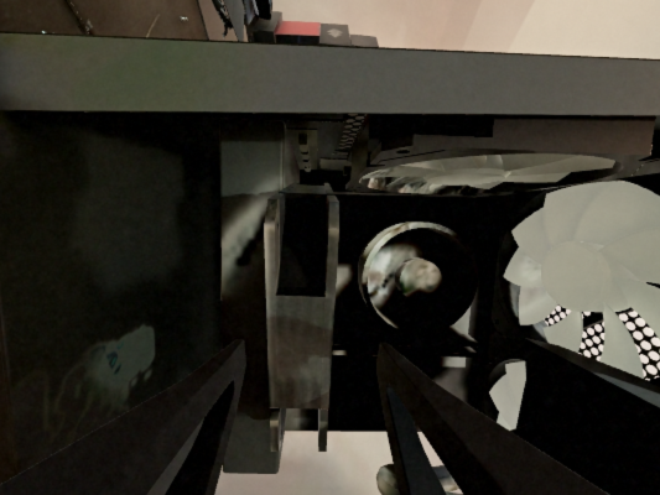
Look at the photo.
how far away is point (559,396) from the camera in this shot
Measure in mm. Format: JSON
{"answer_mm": 133}
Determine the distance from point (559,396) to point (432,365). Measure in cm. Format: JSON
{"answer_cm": 14.7}
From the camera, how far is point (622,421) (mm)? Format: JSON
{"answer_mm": 109}
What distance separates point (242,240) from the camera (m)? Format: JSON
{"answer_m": 0.126}
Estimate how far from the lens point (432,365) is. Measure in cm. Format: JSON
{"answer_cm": 27.1}
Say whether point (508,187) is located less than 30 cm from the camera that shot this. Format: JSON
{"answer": true}
